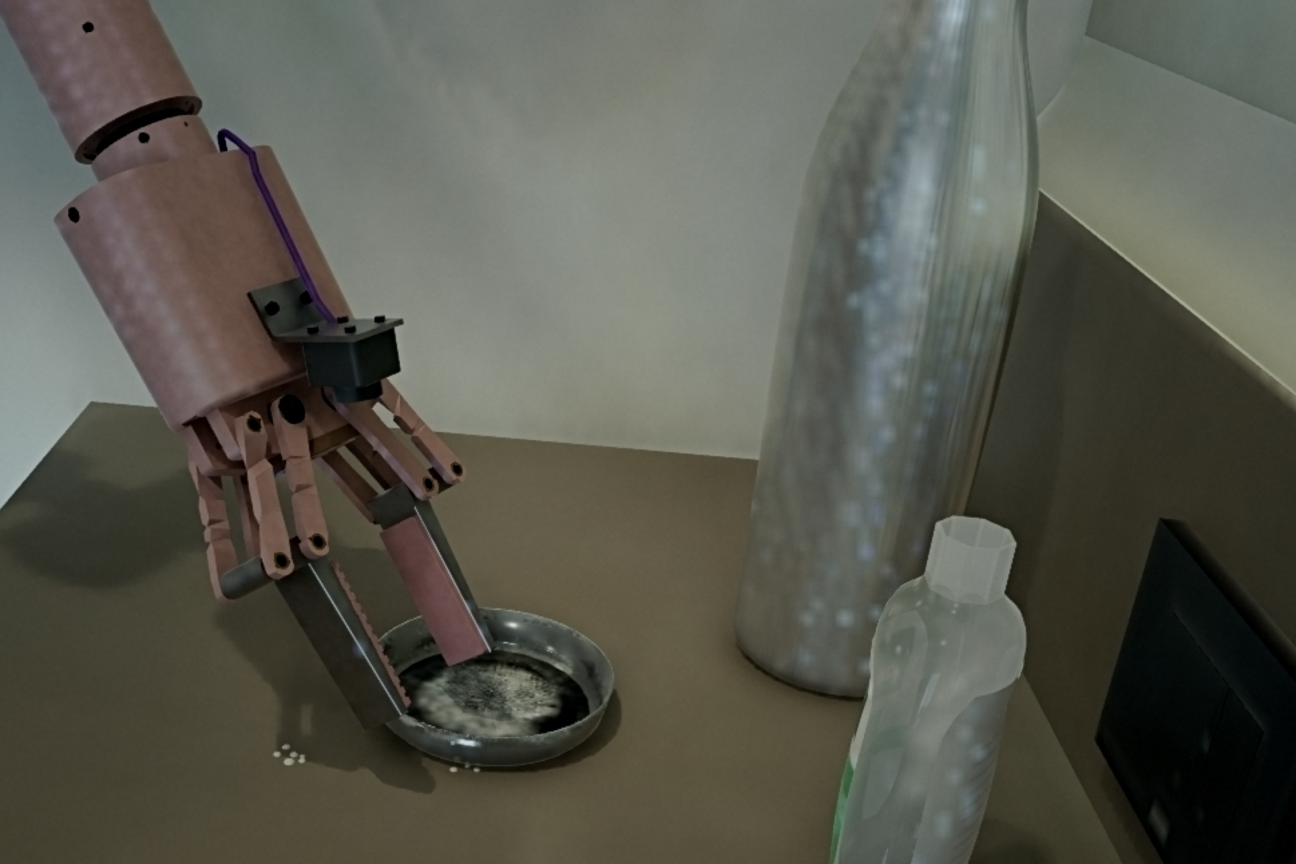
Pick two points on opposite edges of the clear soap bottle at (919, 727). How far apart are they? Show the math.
Physical span ≈ 4.5 cm
Endpoints: (859, 712), (998, 748)
Span in the image = √((998 - 859)² + (748 - 712)²) = 144 px
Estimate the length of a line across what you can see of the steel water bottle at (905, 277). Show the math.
Physical span ≈ 8.7 cm
Endpoints: (789, 255), (1018, 300)
Span in the image = √((1018 - 789)² + (300 - 255)²) = 233 px
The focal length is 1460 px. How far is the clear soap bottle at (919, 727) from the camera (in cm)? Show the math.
Distance = focal length · physical span / span in the image = 1460 · 4.5 / 144 = 45.6 cm
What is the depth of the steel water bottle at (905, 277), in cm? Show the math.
Distance = focal length · physical span / span in the image = 1460 · 8.7 / 233 = 54.5 cm
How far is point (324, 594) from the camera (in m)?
0.49
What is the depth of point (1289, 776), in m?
0.40
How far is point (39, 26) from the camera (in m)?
0.48
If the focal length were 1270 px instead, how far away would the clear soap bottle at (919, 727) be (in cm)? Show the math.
Distance = focal length · physical span / span in the image = 1270 · 4.5 / 144 = 39.7 cm
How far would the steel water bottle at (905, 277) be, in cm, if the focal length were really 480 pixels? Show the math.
Distance = focal length · physical span / span in the image = 480 · 8.7 / 233 = 17.9 cm
